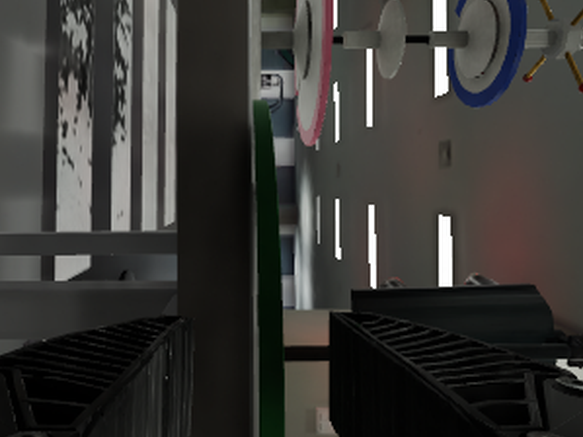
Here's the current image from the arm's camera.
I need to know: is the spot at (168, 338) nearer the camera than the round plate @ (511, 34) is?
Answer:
Yes
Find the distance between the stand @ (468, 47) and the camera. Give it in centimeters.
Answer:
Around 46.0 cm.
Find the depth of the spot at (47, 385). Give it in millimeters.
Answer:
That's 62 mm.
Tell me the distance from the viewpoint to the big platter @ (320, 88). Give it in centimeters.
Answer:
Somewhere near 37.0 cm.
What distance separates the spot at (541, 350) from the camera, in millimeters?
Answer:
Looks like 1715 mm.
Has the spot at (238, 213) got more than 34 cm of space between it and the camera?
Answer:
No
